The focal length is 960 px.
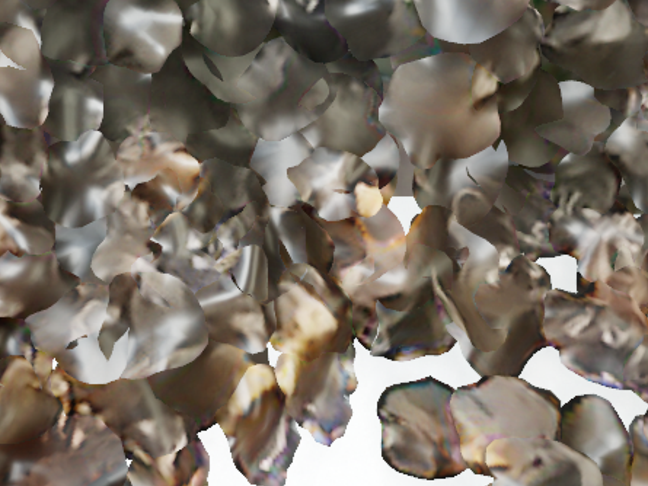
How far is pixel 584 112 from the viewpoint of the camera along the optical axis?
38.5 centimetres

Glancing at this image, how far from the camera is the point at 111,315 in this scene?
1.067 ft

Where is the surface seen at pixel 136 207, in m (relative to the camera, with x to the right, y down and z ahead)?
(-0.069, -0.013, 0.351)

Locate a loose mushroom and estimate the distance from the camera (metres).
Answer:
(67, 466), 0.307 metres

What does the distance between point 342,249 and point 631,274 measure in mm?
113

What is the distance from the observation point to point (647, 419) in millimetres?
336

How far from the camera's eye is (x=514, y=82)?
368 millimetres

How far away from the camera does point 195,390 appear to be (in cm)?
33.4

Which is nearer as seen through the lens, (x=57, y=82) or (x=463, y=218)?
(x=57, y=82)

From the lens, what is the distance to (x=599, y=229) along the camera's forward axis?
0.385 meters

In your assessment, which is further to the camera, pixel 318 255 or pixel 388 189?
pixel 388 189

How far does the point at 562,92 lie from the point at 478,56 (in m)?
0.058

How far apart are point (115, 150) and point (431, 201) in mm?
127

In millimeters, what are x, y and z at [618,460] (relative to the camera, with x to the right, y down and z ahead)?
(96, 71, 318)

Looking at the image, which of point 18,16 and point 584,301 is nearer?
point 18,16

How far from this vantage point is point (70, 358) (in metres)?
0.320

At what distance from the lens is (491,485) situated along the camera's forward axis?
11.99 inches

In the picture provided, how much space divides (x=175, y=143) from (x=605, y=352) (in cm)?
17.7
